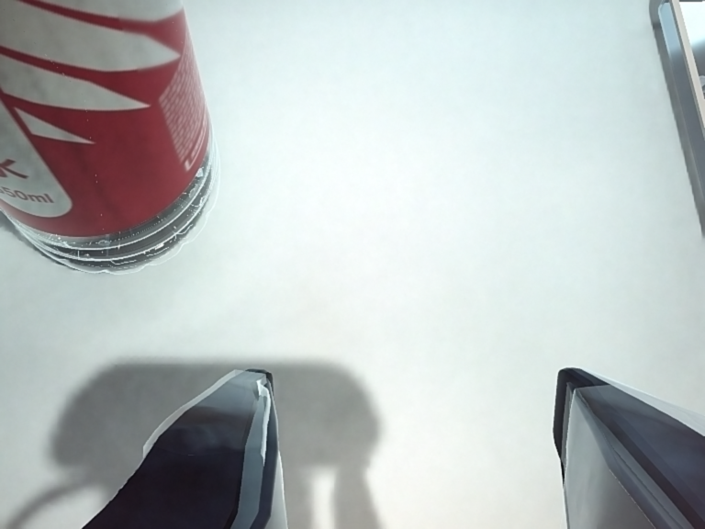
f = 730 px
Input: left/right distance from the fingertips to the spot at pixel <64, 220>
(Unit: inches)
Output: Left 3 inches.
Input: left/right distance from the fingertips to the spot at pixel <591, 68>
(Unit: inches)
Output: Right 3 inches.
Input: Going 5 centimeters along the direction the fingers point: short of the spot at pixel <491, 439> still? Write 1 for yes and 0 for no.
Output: 1
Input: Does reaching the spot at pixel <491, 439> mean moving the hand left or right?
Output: Right.
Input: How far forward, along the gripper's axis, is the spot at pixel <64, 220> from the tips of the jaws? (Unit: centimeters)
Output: 11 centimeters.
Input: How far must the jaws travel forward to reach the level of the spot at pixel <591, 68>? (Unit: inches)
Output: 8 inches.
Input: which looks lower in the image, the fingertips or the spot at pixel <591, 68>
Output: The fingertips.
